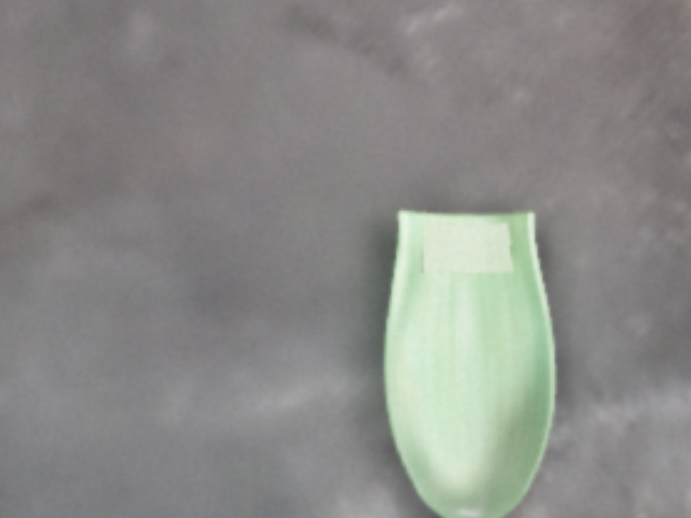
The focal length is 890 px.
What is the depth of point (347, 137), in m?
0.17
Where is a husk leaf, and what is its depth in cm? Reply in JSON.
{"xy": [471, 444], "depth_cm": 18.4}
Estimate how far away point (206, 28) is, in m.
0.17
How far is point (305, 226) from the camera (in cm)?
17.9
